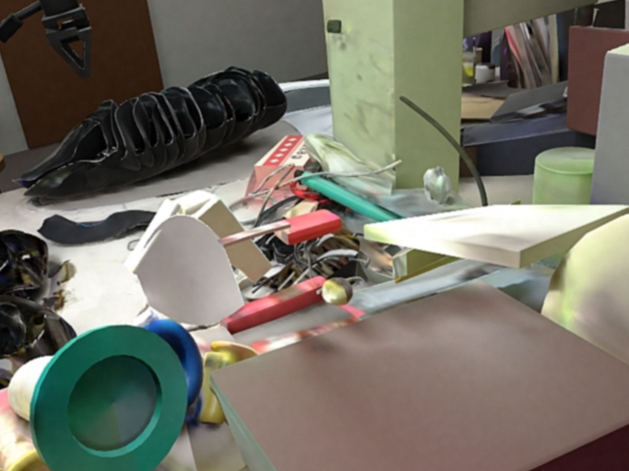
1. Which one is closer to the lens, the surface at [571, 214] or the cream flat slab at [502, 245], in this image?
cream flat slab at [502, 245]
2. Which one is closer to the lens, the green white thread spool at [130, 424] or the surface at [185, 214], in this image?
green white thread spool at [130, 424]
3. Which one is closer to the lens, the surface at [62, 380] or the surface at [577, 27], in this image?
surface at [62, 380]
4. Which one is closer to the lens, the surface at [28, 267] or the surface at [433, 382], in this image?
surface at [433, 382]
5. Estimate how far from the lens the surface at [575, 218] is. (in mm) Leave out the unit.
444
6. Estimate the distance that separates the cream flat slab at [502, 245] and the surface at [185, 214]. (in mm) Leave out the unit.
269
